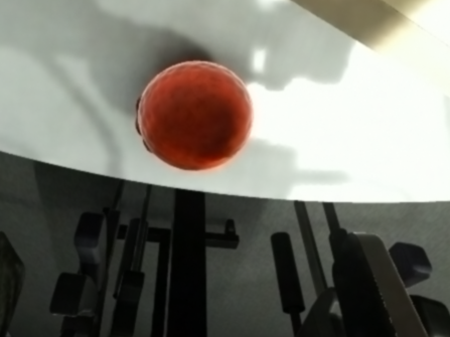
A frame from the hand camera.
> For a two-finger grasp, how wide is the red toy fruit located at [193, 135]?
42 mm
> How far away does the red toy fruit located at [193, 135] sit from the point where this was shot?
111 mm
